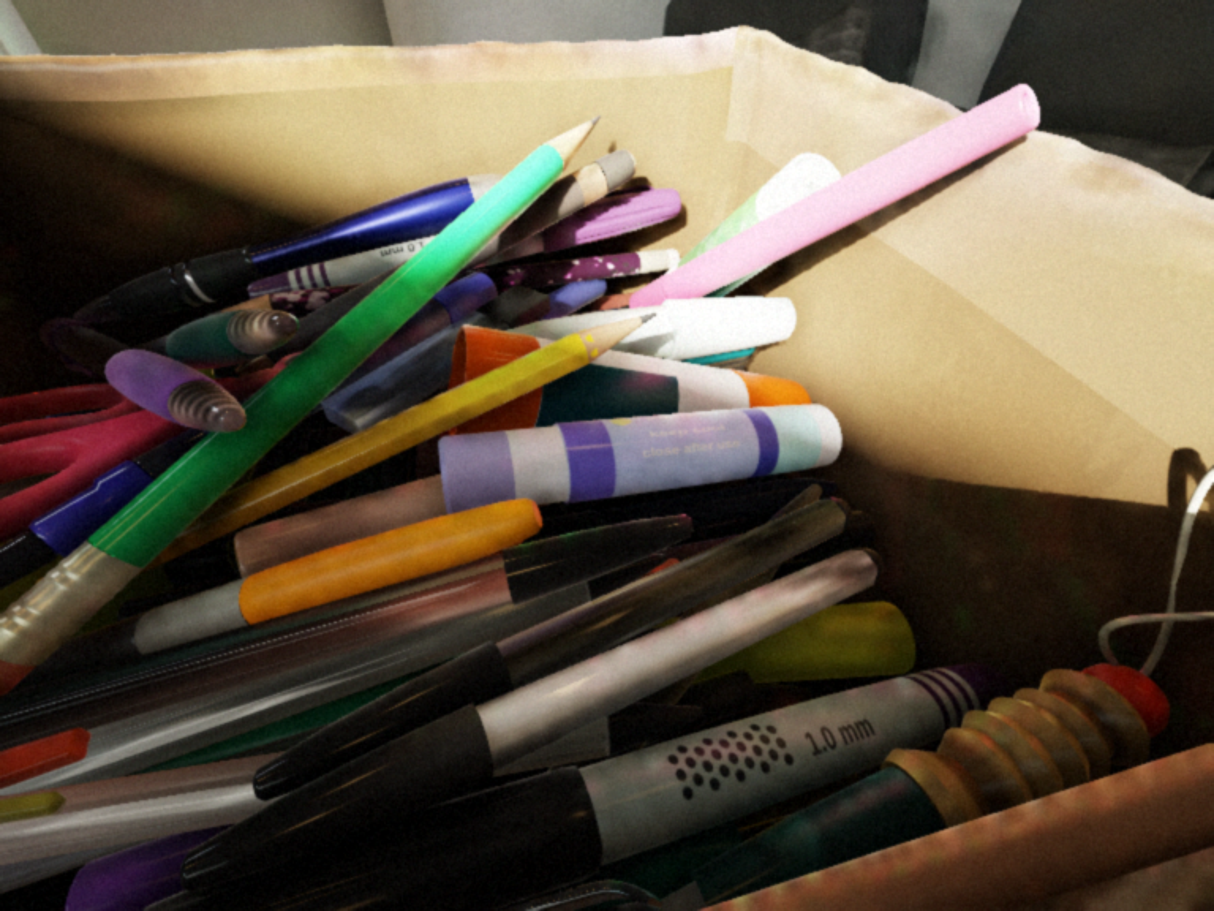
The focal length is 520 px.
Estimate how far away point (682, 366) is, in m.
0.142
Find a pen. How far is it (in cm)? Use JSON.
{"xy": [204, 657], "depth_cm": 7.4}
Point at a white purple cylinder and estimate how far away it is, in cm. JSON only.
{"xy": [636, 446], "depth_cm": 11.2}
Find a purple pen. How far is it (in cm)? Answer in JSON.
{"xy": [195, 407], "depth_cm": 8.1}
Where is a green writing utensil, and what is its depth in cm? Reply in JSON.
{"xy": [24, 631], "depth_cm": 7.8}
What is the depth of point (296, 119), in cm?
14.4
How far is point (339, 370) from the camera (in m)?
0.106
